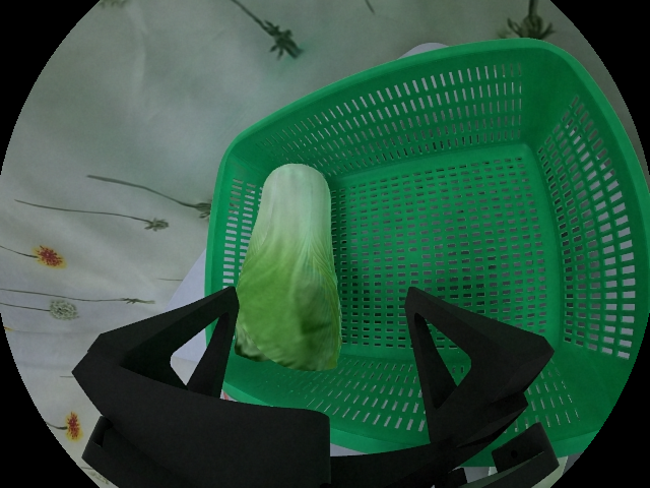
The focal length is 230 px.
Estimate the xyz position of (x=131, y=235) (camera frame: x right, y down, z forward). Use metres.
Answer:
(-0.312, -0.014, 0.276)

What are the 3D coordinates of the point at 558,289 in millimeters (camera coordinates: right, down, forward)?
(190, 37, 114)

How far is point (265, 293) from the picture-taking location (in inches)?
6.69

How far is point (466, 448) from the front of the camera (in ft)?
0.161

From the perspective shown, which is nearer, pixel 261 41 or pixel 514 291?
pixel 514 291

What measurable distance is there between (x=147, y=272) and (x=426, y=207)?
1.690ft

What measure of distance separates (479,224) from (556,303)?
0.327 feet

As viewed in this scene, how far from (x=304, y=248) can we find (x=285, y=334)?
0.227ft

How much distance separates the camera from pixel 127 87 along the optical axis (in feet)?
0.415

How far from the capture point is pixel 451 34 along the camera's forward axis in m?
0.189

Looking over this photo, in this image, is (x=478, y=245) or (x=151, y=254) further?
(x=151, y=254)

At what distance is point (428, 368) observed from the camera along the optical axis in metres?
0.085

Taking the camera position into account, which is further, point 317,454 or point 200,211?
point 200,211

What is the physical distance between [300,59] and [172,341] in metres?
0.296

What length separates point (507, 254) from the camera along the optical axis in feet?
0.482

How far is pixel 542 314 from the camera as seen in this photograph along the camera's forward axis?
0.401 feet

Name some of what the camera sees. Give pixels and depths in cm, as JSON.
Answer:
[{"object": "green plastic basket", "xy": [259, 146], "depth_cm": 21.7}]

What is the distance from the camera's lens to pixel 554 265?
120 millimetres
